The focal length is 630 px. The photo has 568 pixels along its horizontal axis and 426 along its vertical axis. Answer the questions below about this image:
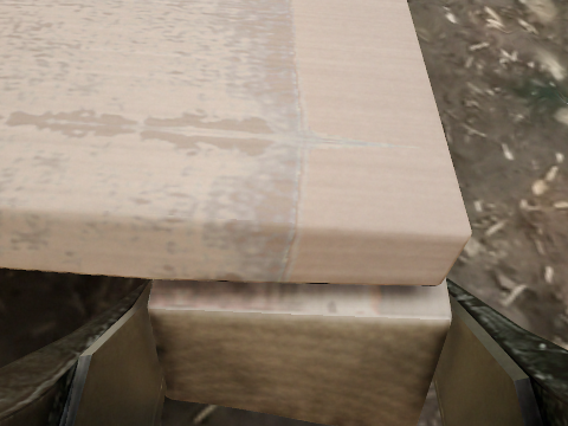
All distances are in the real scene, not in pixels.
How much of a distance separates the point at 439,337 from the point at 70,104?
0.287 ft

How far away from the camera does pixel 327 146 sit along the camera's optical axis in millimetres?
128

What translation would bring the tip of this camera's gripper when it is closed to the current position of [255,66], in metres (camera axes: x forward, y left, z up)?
(0.005, 0.009, 0.049)

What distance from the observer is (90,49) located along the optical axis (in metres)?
0.15

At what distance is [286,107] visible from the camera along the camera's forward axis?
13.7 cm

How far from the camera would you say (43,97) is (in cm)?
13.2

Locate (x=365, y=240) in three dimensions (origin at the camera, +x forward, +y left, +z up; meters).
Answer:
(0.112, -0.014, -0.005)

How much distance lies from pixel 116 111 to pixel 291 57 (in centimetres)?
4.6

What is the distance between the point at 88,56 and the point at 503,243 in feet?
0.56

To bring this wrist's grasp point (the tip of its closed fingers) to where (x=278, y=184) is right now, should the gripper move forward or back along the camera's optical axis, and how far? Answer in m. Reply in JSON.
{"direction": "back", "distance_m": 0.025}

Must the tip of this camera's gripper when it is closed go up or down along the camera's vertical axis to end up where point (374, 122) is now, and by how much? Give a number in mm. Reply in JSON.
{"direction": "up", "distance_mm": 34}

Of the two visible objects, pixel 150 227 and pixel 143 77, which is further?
pixel 143 77

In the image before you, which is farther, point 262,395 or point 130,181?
point 262,395

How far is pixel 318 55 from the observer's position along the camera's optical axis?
15.5cm

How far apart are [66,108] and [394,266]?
0.241ft

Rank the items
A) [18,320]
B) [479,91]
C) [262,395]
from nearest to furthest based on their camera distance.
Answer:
[262,395], [18,320], [479,91]

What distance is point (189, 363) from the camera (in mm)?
133

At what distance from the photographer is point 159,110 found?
0.432ft

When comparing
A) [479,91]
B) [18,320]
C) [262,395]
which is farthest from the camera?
[479,91]

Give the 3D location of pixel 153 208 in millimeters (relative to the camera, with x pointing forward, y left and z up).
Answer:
(110, 23, 1)

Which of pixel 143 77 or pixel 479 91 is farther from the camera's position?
pixel 479 91

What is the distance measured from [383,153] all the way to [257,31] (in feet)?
0.18

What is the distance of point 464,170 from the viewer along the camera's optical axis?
26.6cm

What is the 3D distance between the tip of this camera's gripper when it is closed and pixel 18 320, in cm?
11.6

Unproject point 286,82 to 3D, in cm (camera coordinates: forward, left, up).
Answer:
(14.4, -0.1, 3.0)

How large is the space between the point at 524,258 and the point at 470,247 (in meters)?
0.02

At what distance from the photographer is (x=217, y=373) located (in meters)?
0.14
